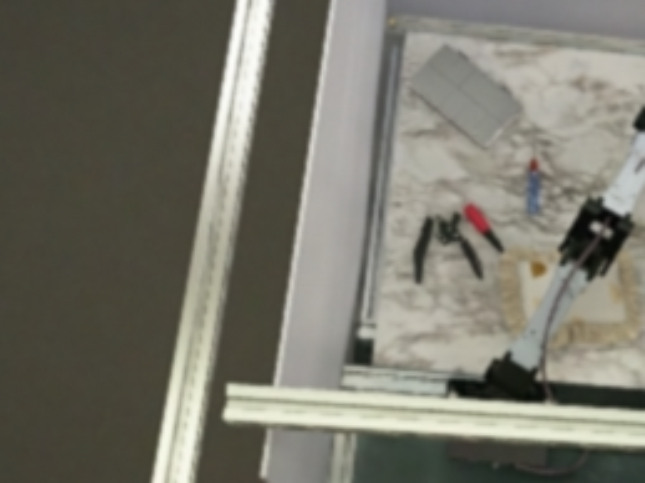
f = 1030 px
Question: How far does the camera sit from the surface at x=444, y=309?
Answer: 1.94 m

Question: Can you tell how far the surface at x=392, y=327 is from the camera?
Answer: 1.93 m

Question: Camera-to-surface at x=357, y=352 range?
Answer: 1.94 m

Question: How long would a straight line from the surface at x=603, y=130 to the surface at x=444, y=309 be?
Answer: 0.50 m

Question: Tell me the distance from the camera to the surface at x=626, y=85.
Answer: 2.08 m

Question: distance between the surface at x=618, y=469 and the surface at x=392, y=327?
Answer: 0.49 m

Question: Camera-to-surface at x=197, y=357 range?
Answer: 0.89 m

